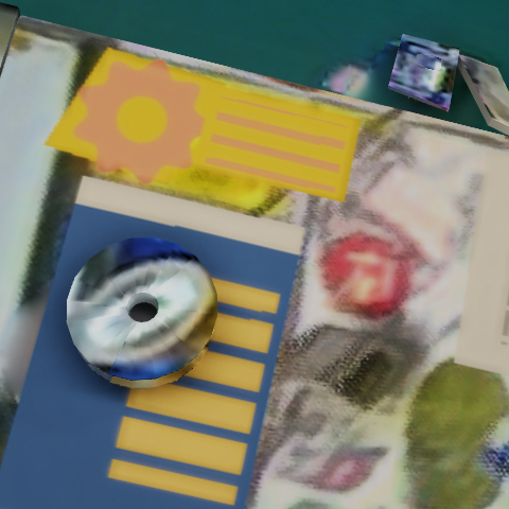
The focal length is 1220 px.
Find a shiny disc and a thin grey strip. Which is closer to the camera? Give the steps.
Shiny disc: pixel (130, 283), depth ~ 31.2 cm
Thin grey strip: pixel (484, 74), depth ~ 37.7 cm
Depths: 31.2 < 37.7
Answer: shiny disc
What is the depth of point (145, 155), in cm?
33.8
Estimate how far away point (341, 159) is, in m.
0.344
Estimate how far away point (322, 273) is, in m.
0.334
